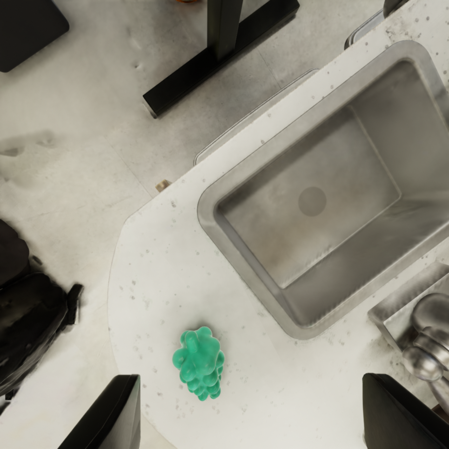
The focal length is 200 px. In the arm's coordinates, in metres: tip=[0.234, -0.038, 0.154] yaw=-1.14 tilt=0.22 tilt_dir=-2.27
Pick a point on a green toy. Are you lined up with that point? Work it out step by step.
Green toy: pixel (195, 362)
Spot straight below the gripper: (221, 262)
Gap right in the image ~ -0.023 m
Gap up in the image ~ -0.069 m
Image right, in the arm's axes = (cos(yaw), sin(yaw)) = (cos(-1.14), sin(-1.14)) = (0.418, -0.909)
Image up, in the arm's axes = (-sin(yaw), cos(yaw)) = (0.909, 0.418)
Move = gap right * image right + gap up * image up = -0.023 * (0.418, -0.909) + (-0.069) * (0.909, 0.418) = (-0.072, -0.008) m
Goal = tip + move = (0.234, -0.038) + (-0.072, -0.008) = (0.162, -0.046) m
Length of the move = sqrt((-0.072)**2 + (-0.008)**2) = 0.072 m
Lined up (within 0.02 m)? 0.072 >= 0.02, so no
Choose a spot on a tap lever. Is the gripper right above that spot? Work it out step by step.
Tap lever: pixel (420, 361)
Spot straight below the gripper: (221, 262)
Gap right in the image ~ 0.162 m
Gap up in the image ~ -0.074 m
Image right, in the arm's axes = (cos(yaw), sin(yaw)) = (cos(-1.14), sin(-1.14)) = (0.418, -0.909)
Image up, in the arm's axes = (-sin(yaw), cos(yaw)) = (0.909, 0.418)
Move = gap right * image right + gap up * image up = 0.162 * (0.418, -0.909) + (-0.074) * (0.909, 0.418) = (0.000, -0.178) m
Goal = tip + move = (0.234, -0.038) + (0.000, -0.178) = (0.234, -0.216) m
Length of the move = sqrt(0.000**2 + (-0.178)**2) = 0.178 m
Lined up (within 0.02 m)? 0.178 >= 0.02, so no
